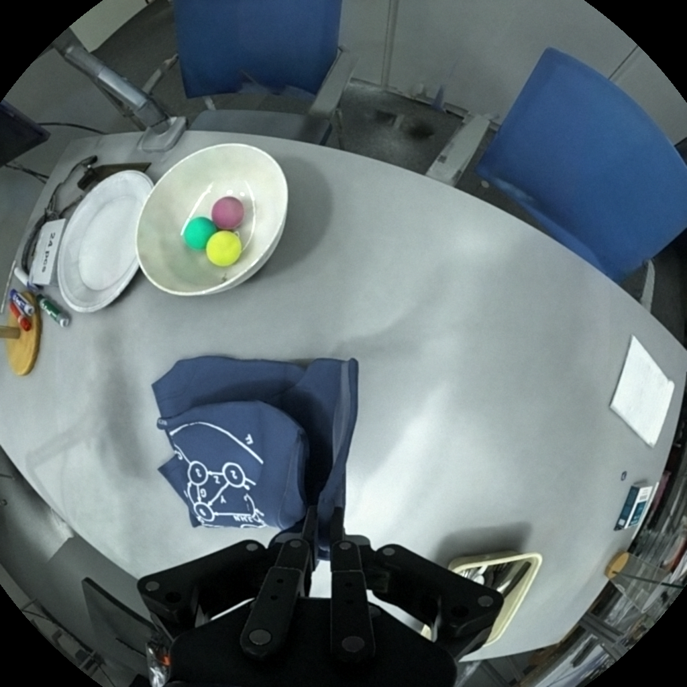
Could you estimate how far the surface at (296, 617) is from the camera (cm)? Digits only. 6.2
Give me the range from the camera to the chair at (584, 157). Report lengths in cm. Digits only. 34.7
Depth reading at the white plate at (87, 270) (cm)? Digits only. 31.9
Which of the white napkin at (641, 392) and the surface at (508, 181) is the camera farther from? surface at (508, 181)
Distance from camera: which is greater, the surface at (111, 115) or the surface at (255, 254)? surface at (111, 115)
